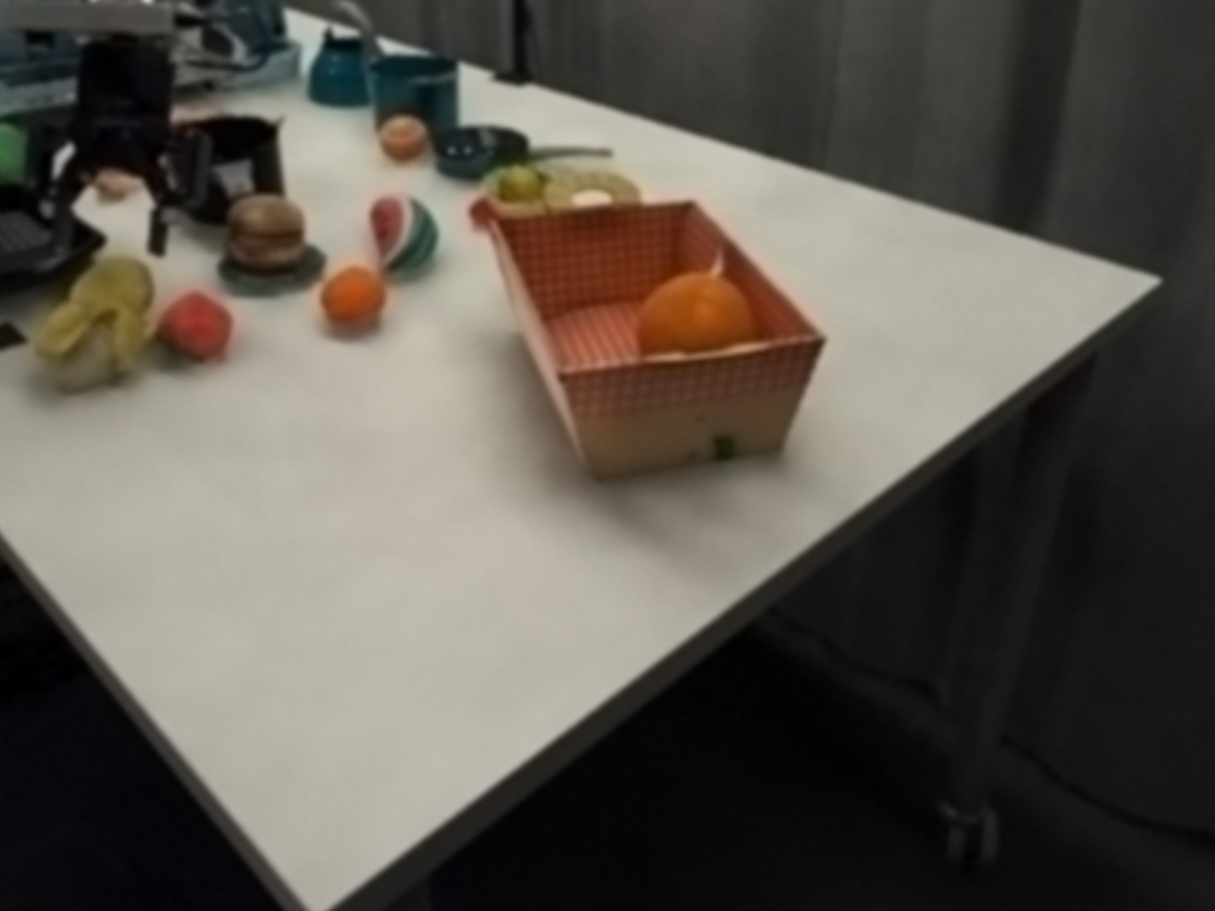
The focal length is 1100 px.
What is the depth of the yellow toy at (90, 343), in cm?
88.9
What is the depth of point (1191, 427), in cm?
118.5
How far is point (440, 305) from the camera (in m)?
0.975
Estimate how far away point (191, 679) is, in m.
0.585
